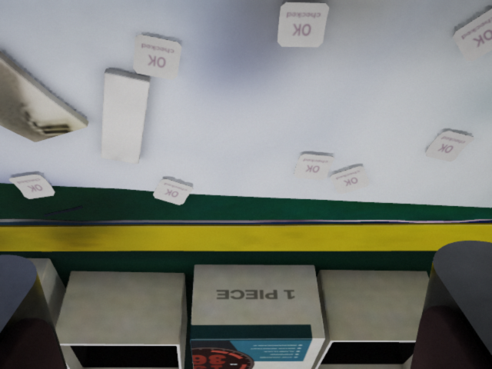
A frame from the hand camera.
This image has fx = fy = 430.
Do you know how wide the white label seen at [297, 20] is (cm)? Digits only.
2.1
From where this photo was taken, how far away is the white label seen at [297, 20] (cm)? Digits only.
18.8
